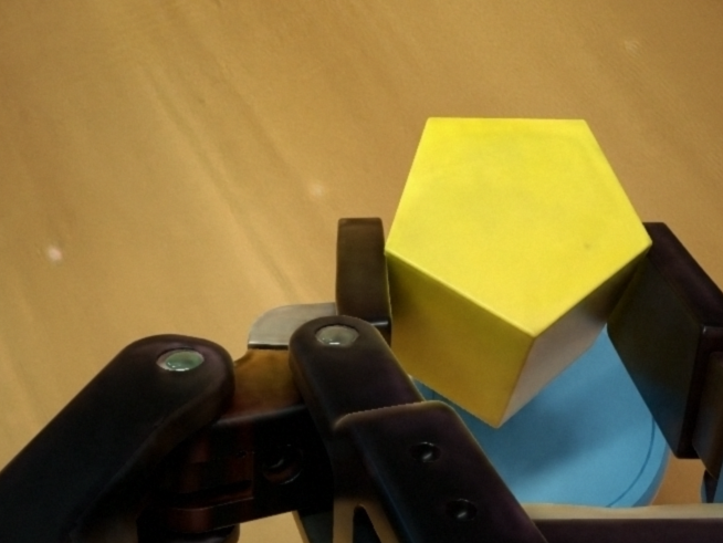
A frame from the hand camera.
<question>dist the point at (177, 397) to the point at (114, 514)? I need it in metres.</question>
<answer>0.015 meters</answer>
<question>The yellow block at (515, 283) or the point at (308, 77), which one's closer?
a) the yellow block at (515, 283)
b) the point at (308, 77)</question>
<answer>a</answer>
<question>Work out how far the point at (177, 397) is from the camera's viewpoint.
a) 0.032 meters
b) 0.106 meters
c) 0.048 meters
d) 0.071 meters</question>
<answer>b</answer>
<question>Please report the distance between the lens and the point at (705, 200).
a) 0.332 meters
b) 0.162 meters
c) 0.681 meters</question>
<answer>a</answer>
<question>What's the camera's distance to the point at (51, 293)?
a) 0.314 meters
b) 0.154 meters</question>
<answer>a</answer>
